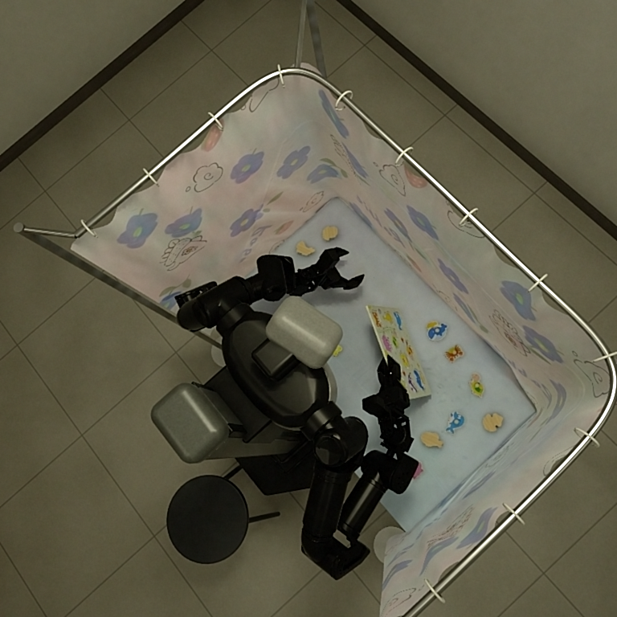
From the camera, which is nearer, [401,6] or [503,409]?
[503,409]

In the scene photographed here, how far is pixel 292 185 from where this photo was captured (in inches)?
69.07

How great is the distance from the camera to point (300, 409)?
1298 millimetres

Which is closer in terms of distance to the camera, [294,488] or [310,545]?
[310,545]

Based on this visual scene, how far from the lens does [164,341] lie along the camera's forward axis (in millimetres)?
2826

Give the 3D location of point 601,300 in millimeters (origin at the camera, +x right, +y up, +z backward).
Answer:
(1326, 38, -2594)

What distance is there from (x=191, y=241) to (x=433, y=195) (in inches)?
26.65

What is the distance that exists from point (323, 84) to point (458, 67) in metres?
1.775

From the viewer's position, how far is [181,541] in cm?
214.7

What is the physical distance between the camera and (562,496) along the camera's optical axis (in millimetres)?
2428

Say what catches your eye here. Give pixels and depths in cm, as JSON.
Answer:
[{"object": "cream wooden board", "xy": [412, 370], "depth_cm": 179.0}]

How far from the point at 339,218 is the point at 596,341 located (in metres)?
1.197

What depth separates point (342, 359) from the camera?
194.2cm

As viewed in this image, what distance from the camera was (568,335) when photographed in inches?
43.76

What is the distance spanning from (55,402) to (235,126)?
2084 millimetres

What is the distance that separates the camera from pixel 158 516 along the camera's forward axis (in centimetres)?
263.3

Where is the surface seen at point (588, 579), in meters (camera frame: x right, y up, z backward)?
(1.146, -1.110, -2.344)

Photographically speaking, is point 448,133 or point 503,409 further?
point 448,133
